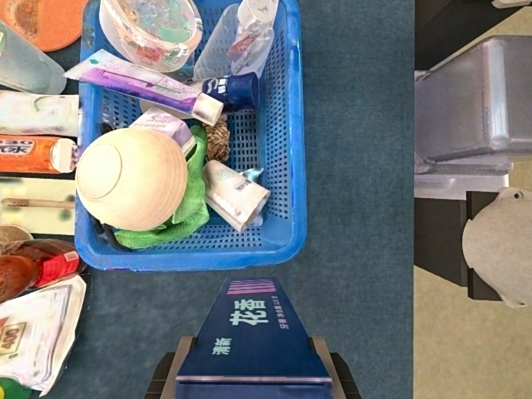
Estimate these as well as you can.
Estimate the distance from the camera to the orange cylinder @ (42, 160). Answer: 0.316 metres
Up-down offset from the TCP line to the white container @ (232, 204), per the wrist camera? Answer: Up 0.007 metres
How far sideways must you move the gripper to be aligned with the blue basket @ (285, 242)? Answer: Right 0.042 metres
I'm trying to aim at the orange cylinder — tell me the sideways and up/down shift. Answer: Left 0.295 metres; up 0.058 metres
to reach the cream bowl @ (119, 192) the gripper should move how much each direction in its frame Answer: Left 0.118 metres; up 0.045 metres; forward 0.115 metres
For the white bag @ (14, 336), what's the left/right correction for the gripper? Answer: Left 0.333 metres
